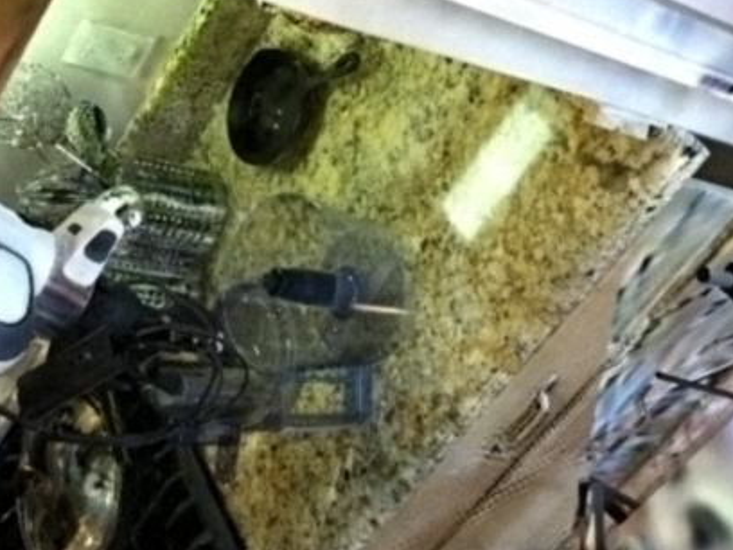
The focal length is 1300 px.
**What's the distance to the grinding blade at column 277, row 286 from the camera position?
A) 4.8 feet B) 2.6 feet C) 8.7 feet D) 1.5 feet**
A

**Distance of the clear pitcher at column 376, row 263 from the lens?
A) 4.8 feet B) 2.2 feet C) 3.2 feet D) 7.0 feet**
A

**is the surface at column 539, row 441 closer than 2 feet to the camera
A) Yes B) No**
B

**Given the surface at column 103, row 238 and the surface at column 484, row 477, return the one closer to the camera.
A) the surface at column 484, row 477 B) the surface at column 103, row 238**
B

